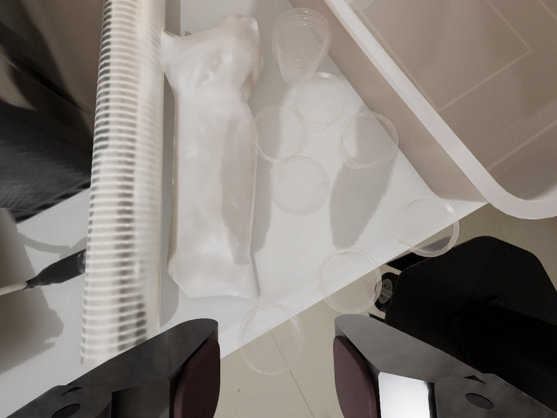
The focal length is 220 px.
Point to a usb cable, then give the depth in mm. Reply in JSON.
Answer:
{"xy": [47, 275], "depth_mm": 153}

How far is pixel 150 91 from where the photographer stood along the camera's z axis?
0.538 ft

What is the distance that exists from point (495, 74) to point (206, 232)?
0.971 feet

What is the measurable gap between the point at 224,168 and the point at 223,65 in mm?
85

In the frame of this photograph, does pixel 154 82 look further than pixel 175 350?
Yes

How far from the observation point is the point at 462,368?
0.213ft

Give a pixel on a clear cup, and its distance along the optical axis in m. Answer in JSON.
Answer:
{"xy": [274, 339], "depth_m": 0.172}

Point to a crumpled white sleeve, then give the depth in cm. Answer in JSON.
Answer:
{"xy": [207, 203], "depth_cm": 17.0}

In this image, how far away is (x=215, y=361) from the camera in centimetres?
9.1

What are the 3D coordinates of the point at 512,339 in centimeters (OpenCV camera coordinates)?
(54.4, 30.3, 50.2)

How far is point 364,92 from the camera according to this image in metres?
0.184

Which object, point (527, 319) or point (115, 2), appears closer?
point (115, 2)

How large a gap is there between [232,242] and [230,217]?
19 mm

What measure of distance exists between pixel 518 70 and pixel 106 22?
35.3cm

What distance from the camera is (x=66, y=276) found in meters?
0.156

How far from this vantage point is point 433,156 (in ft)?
0.510

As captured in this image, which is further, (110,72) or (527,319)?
(527,319)

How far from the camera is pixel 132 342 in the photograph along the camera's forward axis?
0.447 feet

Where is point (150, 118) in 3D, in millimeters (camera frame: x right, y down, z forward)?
(-96, -68, 162)

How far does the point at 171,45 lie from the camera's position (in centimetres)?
17.5
